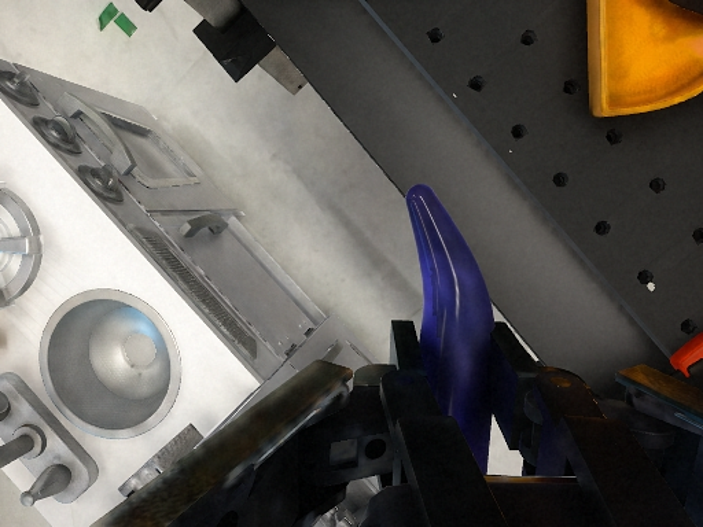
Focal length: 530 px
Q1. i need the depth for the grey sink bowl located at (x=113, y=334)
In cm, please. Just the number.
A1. 62.1

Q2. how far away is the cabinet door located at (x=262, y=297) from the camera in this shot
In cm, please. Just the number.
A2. 73.3

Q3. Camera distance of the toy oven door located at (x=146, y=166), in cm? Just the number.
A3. 76.7

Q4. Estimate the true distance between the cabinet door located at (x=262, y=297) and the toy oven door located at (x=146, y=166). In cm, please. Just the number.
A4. 25.6

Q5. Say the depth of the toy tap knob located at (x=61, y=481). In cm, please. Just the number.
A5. 55.1

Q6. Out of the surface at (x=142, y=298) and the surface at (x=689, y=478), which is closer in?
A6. surface at (x=689, y=478)

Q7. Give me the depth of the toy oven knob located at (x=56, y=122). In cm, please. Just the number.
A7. 60.3

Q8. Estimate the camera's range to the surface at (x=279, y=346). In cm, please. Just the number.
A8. 65.8

